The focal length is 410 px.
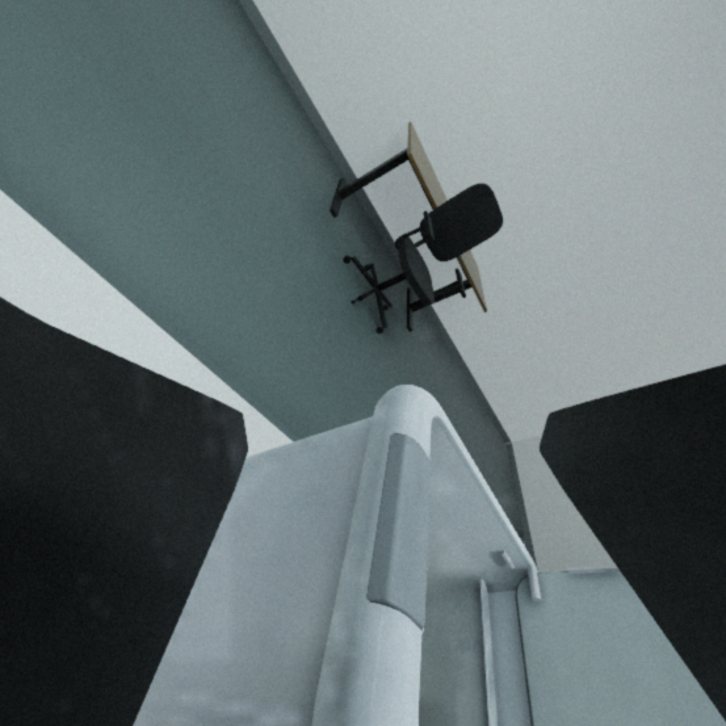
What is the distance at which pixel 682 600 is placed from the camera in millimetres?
61

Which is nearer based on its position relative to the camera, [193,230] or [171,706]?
[171,706]

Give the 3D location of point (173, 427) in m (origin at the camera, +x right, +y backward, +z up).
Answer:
(-0.029, -0.062, -0.010)

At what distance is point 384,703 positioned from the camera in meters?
0.111

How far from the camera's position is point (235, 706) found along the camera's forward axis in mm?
141

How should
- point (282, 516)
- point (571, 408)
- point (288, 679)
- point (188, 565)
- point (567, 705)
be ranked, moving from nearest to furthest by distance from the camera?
point (188, 565) < point (571, 408) < point (288, 679) < point (282, 516) < point (567, 705)

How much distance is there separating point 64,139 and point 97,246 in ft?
1.244

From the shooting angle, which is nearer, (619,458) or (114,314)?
(619,458)

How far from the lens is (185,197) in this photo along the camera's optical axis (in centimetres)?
177.0

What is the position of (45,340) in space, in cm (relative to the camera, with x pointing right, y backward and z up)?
(-3.0, -3.7, 0.2)

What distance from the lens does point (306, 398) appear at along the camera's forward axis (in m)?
2.059

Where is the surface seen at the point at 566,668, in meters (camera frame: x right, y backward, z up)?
(0.131, -0.261, -0.199)

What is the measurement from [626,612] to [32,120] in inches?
71.49

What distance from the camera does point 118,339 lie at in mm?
440

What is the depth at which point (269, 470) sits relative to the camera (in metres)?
0.247

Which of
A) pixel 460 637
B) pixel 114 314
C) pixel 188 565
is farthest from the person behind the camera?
pixel 114 314

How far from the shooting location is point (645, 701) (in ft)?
0.772

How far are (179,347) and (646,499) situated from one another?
52.4cm

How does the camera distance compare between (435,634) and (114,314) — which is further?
(114,314)

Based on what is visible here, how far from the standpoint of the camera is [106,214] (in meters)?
1.386

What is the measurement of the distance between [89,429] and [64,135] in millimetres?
1790

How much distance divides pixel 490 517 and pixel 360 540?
0.168 meters

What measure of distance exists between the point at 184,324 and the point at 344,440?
1464 millimetres
